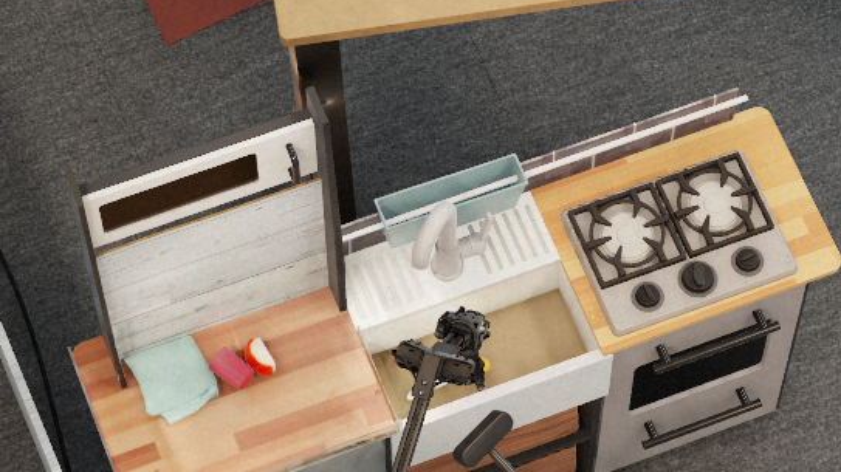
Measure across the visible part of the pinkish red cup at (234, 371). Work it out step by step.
Real size ≈ 5.9 cm
Edges: (215, 355), (247, 382)
Size in pixels = √((247 − 215)² + (382 − 355)²) = 42 px
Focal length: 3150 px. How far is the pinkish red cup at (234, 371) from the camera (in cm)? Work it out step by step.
Distance = focal length × real size ÷ size in pixels = 3150 × 5.9 ÷ 42 = 442.5 cm
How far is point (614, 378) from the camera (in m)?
4.62
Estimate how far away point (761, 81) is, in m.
5.31
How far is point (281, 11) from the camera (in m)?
4.53
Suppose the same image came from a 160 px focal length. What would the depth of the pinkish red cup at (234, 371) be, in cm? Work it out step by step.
Distance = focal length × real size ÷ size in pixels = 160 × 5.9 ÷ 42 = 22.5 cm
